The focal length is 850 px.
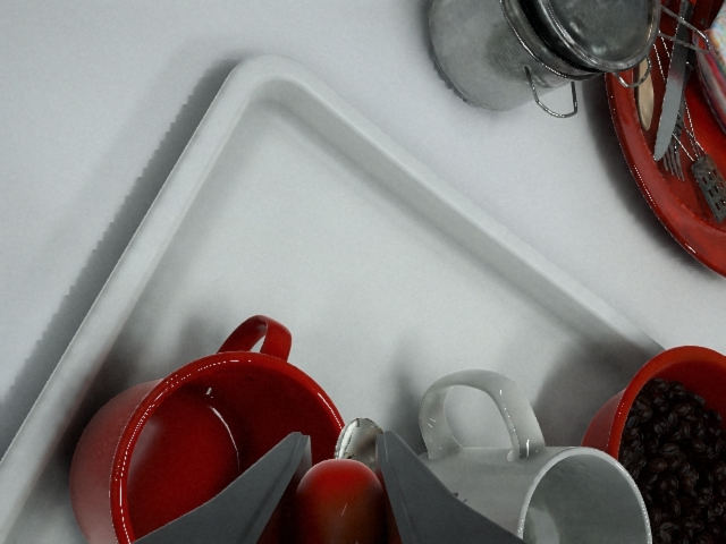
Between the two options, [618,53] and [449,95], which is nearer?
[618,53]

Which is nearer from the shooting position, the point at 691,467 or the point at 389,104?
the point at 389,104

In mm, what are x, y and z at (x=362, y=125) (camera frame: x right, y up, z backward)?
(0, 73, -419)

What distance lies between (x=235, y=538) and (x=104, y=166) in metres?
0.330

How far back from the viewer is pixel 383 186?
0.442 m

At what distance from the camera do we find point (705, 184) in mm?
608

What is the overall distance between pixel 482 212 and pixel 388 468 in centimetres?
36.6

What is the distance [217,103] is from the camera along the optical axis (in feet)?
1.238

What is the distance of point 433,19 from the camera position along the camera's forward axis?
0.483 m

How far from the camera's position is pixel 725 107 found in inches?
23.98

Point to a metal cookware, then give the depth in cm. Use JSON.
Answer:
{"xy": [650, 23], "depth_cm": 46.1}

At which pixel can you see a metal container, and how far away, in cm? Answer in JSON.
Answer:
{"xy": [494, 49], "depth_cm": 45.4}

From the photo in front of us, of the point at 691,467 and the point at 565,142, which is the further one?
the point at 565,142

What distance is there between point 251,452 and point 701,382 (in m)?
0.284

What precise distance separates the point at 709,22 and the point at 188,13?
16.84 inches

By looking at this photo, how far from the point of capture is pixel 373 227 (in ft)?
1.448

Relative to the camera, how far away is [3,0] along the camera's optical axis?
1.193 ft

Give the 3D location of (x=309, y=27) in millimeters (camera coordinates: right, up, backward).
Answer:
(-29, 130, -448)

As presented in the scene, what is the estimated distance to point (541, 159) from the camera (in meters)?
0.526
